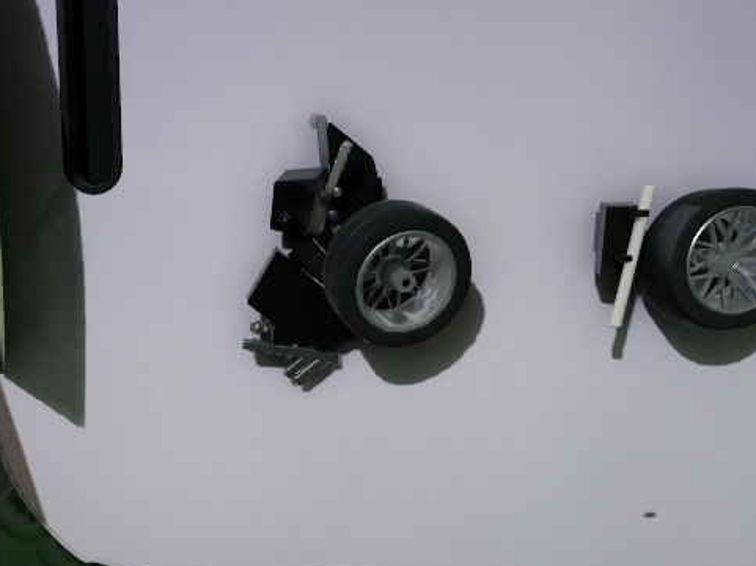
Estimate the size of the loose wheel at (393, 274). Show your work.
Actual size: about 4.8 cm
Edges: (345, 323), (448, 220)
Size in the image = sqrt((448 - 345)^2 + (323 - 220)^2) = 146 px
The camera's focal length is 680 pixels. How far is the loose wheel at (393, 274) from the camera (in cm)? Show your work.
Distance from the camera = focal length * actual size / size in the image = 680 * 4.8 / 146 = 22.4 cm
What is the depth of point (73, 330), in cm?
26.3
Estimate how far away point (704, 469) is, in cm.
26.6
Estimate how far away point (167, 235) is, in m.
0.256
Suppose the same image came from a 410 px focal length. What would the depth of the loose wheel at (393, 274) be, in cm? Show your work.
Distance from the camera = focal length * actual size / size in the image = 410 * 4.8 / 146 = 13.5 cm
